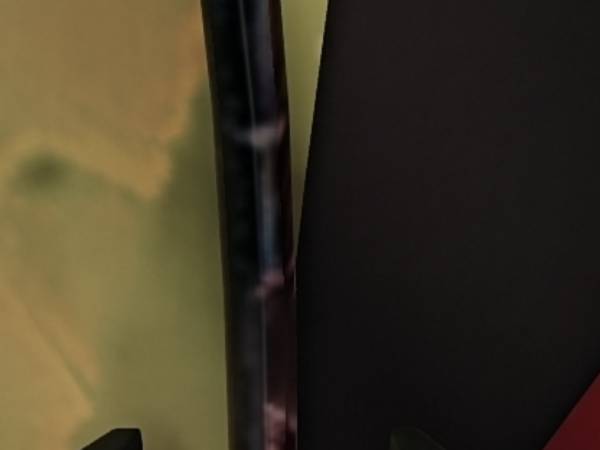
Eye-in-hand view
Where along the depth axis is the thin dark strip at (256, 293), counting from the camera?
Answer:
0.140 m
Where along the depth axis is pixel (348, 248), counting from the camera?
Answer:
0.148 m
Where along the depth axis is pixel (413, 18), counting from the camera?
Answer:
0.138 m
